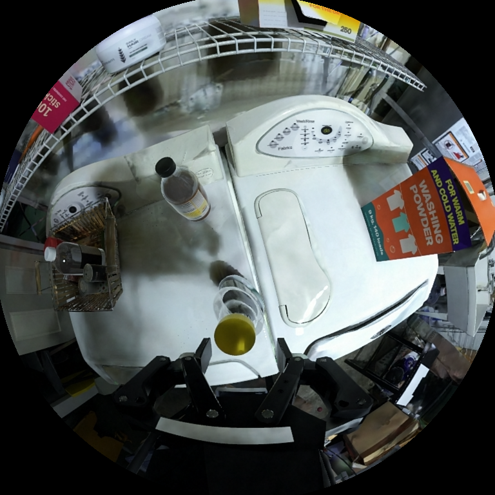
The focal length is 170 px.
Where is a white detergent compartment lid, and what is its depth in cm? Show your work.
Location: (287, 229)
Opposite edges: (268, 262), (312, 251)
Apparent span = sqrt((312 - 268)^2 + (262 - 251)^2) = 45 px
Physical span ≈ 9.9 cm
Distance from the camera = focal length * physical span / apparent span = 170 * 9.9 / 45 = 37.4 cm
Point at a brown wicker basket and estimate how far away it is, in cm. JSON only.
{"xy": [110, 236], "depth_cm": 24.3}
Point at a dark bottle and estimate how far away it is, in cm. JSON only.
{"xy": [66, 254], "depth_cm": 22.4}
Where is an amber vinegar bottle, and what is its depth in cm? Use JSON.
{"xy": [191, 207], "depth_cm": 30.1}
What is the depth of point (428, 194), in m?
0.173
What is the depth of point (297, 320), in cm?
34.5
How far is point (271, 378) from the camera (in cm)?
67.1
